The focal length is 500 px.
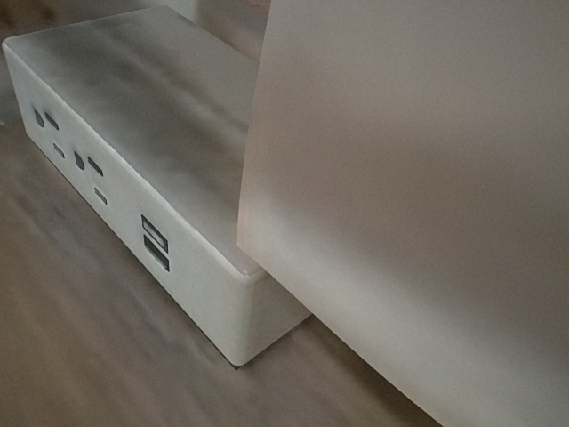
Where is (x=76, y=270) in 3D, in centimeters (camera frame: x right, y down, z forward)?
(-7.0, 1.9, 16.9)

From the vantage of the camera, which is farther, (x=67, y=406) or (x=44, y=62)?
(x=44, y=62)

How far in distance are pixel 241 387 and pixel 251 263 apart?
0.156 ft

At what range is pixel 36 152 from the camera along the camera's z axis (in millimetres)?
209

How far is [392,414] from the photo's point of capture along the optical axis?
14.4 centimetres

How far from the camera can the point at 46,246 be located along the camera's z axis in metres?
0.17

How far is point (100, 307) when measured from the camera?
0.525 feet

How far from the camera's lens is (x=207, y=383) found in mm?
146

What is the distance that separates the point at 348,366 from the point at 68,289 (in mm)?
93

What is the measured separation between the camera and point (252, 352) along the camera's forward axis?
0.14 metres

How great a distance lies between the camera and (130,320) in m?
0.16

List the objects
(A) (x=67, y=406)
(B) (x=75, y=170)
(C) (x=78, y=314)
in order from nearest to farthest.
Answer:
(A) (x=67, y=406)
(C) (x=78, y=314)
(B) (x=75, y=170)

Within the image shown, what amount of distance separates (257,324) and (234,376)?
2.5 cm

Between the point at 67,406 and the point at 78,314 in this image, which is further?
the point at 78,314

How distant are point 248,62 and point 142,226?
0.254 feet

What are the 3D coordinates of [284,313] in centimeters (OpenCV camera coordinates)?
(0.0, 2.8, 14.3)

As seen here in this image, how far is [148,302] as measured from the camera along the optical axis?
0.16 m

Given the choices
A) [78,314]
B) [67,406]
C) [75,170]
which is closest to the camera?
[67,406]

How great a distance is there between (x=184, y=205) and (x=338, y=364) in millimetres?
68

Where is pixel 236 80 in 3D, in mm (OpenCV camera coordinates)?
(-17, -47, 178)

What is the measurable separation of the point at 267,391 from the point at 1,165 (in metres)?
0.14

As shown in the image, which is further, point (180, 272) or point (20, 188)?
point (20, 188)

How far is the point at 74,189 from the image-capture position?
7.72 inches
